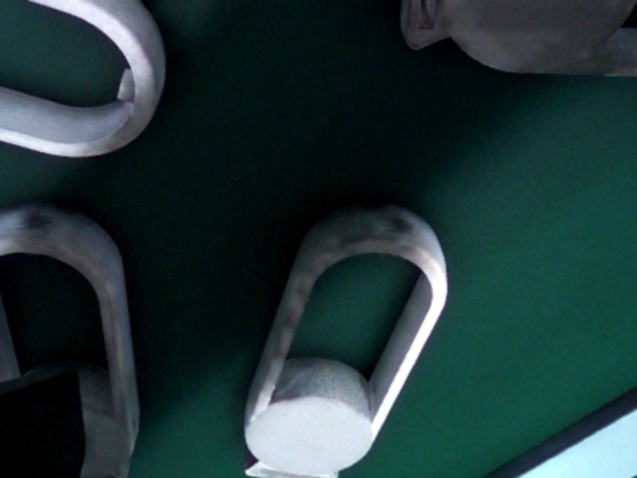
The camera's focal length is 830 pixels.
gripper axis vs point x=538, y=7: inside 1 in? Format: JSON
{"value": false}

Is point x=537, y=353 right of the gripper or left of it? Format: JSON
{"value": "right"}

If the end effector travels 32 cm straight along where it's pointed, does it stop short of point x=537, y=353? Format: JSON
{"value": false}

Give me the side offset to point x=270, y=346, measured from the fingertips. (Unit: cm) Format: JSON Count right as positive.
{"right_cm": -3}

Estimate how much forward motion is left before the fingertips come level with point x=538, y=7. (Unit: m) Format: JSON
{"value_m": 0.12}

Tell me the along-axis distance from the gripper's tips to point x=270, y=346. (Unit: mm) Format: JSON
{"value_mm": 175}

